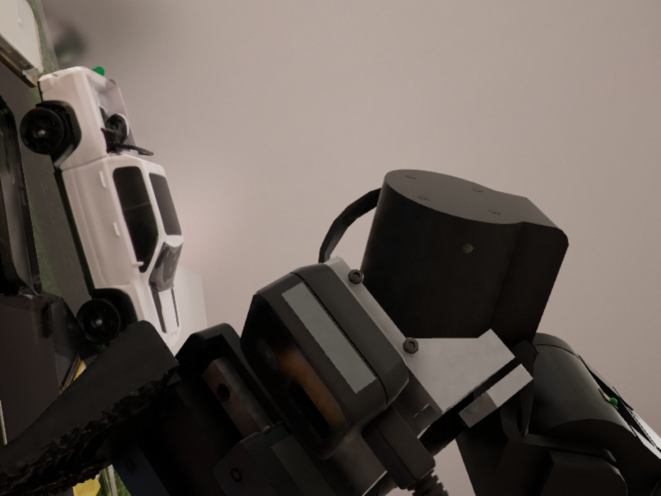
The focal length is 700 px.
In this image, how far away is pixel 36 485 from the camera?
0.21 m

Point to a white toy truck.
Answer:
(83, 127)

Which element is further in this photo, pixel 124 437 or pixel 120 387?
pixel 124 437

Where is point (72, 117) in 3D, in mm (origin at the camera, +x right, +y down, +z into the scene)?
(-213, -108, 575)

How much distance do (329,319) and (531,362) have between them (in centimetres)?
12.8

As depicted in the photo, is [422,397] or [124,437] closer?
[422,397]

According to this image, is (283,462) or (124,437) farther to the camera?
(124,437)

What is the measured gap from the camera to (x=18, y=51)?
58.2 centimetres

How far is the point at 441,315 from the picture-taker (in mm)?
259

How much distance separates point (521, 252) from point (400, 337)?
97 millimetres

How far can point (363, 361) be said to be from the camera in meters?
0.17

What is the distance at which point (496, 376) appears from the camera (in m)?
0.29

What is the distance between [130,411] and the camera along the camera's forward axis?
21.1cm

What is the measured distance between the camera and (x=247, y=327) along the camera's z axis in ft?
0.62

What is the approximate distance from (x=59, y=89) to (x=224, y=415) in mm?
430

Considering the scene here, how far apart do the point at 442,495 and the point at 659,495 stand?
0.517 feet

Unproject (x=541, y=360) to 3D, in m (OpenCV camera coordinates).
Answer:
(0.096, 0.051, 0.315)

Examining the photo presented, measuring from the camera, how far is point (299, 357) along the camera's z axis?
0.17 m
